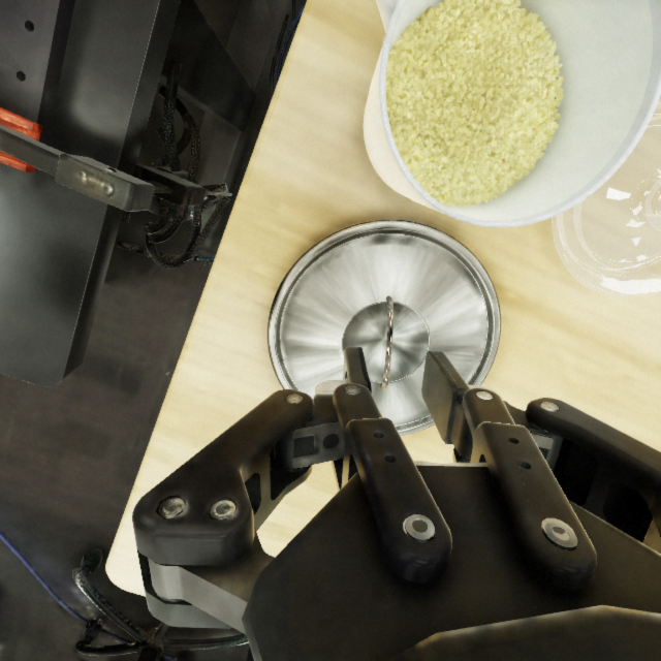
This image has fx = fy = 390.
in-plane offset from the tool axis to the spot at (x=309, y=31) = left: 3.5 centimetres, up: 13.5 centimetres
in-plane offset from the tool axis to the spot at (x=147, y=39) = left: 13.0 centimetres, up: 15.3 centimetres
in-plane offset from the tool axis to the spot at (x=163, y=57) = left: 13.0 centimetres, up: 15.0 centimetres
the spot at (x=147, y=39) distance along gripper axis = 11.2 centimetres
